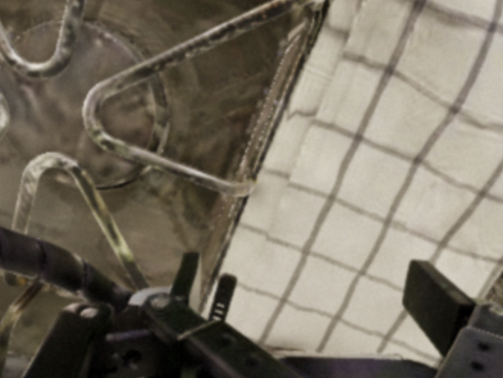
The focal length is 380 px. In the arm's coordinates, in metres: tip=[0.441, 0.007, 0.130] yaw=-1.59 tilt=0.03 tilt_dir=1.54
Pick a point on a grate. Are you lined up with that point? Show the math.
Grate: pixel (278, 6)
Where the gripper would land: (285, 219)
Offset right in the picture ≈ -0.015 m
Offset up in the picture ≈ 0.109 m
Picture right, in the arm's axes = (cos(yaw), sin(yaw)) = (cos(-1.59), sin(-1.59)) = (-0.019, -1.000)
Picture up, in the arm's axes = (-sin(yaw), cos(yaw)) = (1.000, -0.019)
Move = offset right × picture right + offset up × picture up = -0.015 × (-0.019, -1.000) + 0.109 × (1.000, -0.019) = (0.109, 0.013) m
New position = tip + move = (0.441, 0.007) + (0.109, 0.013) = (0.550, 0.020) m
Length of the move = √(0.109² + 0.013²) = 0.110 m
Lined up (within 0.02 m)? 0.110 ≥ 0.02, so no
